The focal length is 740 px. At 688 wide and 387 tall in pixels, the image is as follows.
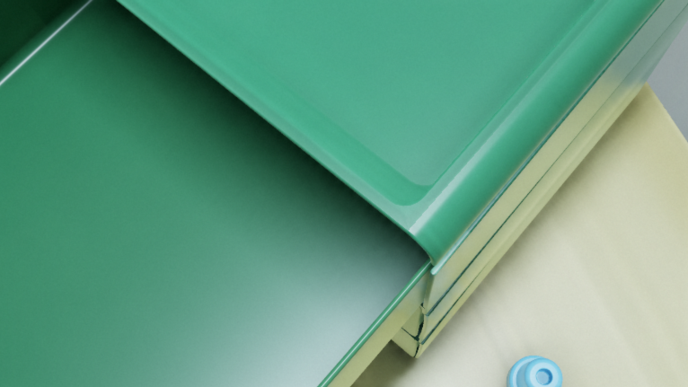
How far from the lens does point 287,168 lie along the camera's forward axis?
27.1cm

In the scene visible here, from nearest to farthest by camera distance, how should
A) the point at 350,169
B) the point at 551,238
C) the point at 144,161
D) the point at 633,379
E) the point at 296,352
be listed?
the point at 350,169 → the point at 296,352 → the point at 144,161 → the point at 633,379 → the point at 551,238

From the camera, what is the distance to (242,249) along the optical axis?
261mm

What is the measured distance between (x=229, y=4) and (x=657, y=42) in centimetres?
18.4

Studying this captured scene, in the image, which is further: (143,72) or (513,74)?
(143,72)

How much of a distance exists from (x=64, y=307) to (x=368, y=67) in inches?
5.51

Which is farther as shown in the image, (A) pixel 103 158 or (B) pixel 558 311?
(B) pixel 558 311

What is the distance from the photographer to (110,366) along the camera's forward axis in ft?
0.821

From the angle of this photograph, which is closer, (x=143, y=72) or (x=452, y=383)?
(x=143, y=72)

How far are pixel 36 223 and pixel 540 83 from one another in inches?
7.28

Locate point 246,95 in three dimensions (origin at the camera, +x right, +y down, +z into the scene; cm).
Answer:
(-2.6, -2.6, 19.9)

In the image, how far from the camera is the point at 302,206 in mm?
265

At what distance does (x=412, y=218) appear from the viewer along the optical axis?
18.4 cm

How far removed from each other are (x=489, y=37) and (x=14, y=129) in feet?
0.609

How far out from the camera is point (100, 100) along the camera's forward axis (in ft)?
0.937

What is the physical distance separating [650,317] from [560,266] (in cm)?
5.4

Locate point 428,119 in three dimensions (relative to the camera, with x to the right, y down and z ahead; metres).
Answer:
(0.023, -0.020, 0.196)

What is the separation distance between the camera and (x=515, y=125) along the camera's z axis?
7.52 inches

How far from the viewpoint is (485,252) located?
283mm

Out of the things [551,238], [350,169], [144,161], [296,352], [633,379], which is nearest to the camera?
[350,169]

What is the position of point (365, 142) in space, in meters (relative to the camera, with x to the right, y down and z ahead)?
(0.006, -0.014, 0.195)

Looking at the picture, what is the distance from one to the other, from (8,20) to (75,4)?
0.099ft

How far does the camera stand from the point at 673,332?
0.396m
